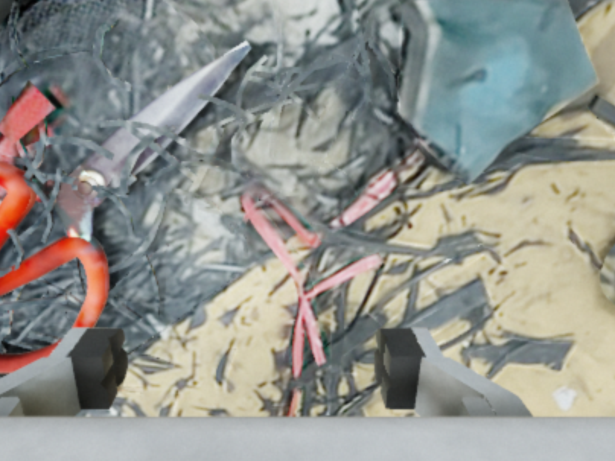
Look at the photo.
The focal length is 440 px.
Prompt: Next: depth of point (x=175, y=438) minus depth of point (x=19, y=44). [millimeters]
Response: -128 millimetres

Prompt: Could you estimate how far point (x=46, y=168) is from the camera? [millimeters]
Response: 218 millimetres

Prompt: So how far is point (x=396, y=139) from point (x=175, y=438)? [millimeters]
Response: 200 millimetres

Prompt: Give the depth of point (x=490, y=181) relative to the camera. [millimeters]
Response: 260 millimetres

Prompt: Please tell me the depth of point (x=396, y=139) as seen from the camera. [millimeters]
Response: 245 millimetres

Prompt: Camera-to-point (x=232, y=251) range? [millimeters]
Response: 253 millimetres

